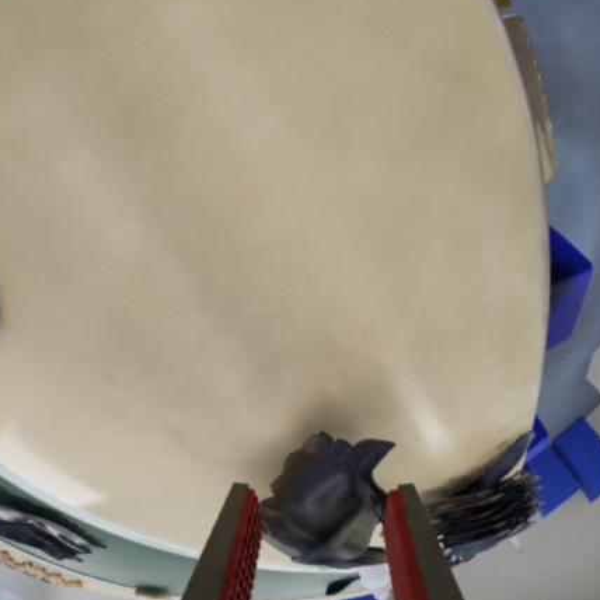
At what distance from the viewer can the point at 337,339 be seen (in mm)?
107

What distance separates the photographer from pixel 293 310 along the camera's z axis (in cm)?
9.8

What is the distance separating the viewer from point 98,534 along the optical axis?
19.5 cm

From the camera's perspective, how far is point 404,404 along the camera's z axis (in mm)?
138

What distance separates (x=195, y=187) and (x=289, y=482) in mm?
115

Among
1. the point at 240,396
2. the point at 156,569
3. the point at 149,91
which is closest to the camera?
the point at 149,91

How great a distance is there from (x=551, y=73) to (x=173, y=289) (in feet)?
4.543

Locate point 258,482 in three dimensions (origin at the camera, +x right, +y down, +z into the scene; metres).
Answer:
(-0.025, 0.102, 0.154)

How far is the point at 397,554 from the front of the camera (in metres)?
0.061

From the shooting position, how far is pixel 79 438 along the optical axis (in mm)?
113

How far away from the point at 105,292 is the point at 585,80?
1.636 m

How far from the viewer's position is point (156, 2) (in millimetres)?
45

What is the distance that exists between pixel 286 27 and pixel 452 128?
5.4 cm

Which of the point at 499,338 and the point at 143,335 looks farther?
the point at 499,338

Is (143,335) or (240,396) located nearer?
(143,335)

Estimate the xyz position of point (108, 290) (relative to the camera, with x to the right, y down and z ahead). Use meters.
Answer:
(-0.058, -0.003, 0.082)

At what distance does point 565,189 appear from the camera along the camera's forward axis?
3.051 ft
